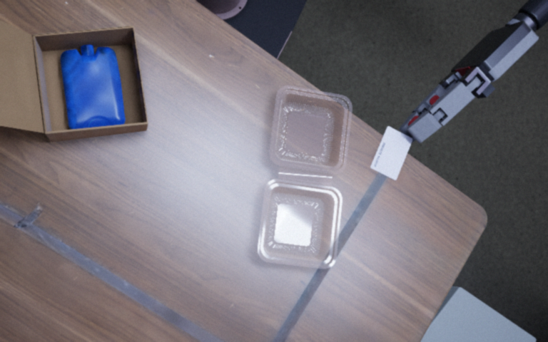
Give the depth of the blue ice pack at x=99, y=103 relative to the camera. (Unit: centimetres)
Roughly 101.3 centimetres
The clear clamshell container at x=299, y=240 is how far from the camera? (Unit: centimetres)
Roughly 109.2 centimetres
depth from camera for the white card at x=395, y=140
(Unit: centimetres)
Roughly 115.2 centimetres
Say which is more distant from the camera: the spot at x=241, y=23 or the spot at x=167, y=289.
The spot at x=241, y=23
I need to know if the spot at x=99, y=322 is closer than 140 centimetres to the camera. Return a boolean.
True
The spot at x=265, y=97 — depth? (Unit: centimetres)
Roughly 111.0 centimetres
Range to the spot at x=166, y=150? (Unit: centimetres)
Roughly 106.2 centimetres
